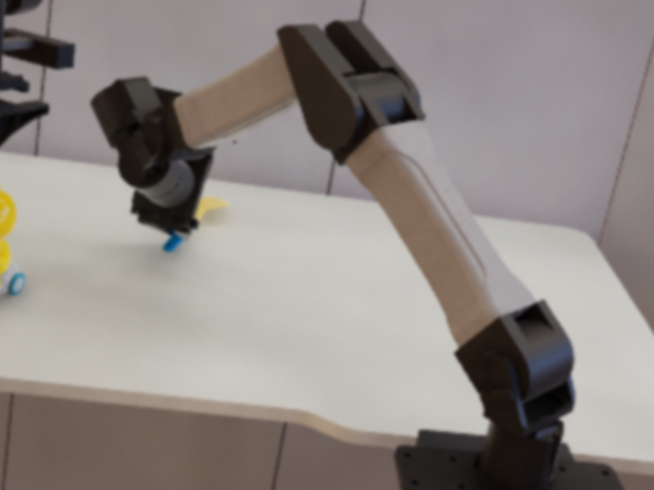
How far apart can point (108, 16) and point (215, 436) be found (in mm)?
661

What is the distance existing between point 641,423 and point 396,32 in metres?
0.628

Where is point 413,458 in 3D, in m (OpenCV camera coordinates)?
(0.075, 0.183, 1.085)

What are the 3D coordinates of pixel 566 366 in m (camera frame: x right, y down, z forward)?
(0.200, 0.101, 1.050)

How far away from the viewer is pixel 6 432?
1.882 metres

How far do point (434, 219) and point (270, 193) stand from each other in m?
0.686

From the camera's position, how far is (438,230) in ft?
3.474

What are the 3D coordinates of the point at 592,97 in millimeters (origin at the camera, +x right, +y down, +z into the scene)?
(369, -205, 1722)

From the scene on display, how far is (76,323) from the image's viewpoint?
4.282 ft

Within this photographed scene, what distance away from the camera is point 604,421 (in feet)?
4.294

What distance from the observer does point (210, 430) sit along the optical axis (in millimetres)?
1904

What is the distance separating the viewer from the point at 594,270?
5.488ft

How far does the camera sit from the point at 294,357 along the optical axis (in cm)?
131.9

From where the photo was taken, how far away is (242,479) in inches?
76.55

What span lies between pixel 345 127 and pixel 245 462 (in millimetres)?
965

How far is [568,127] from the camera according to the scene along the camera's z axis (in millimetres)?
1738
